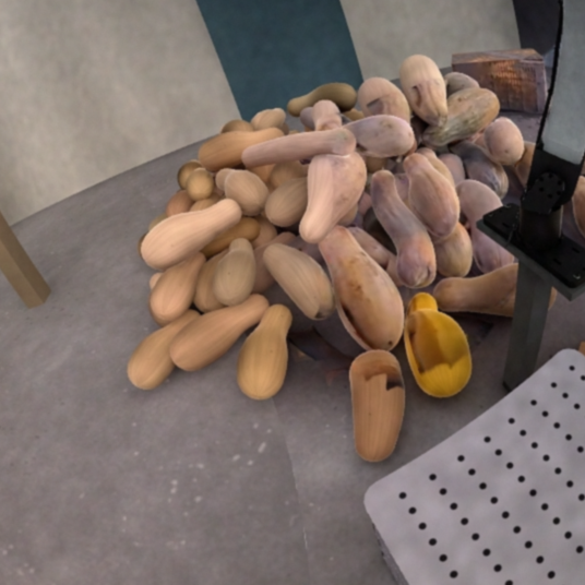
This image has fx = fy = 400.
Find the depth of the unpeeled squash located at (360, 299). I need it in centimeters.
81 cm
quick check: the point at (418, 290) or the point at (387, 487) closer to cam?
the point at (387, 487)
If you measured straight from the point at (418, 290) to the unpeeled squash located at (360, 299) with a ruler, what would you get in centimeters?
24 cm
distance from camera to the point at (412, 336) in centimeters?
75 cm
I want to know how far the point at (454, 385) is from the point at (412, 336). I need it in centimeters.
13 cm
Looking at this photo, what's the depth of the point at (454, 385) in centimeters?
67 cm
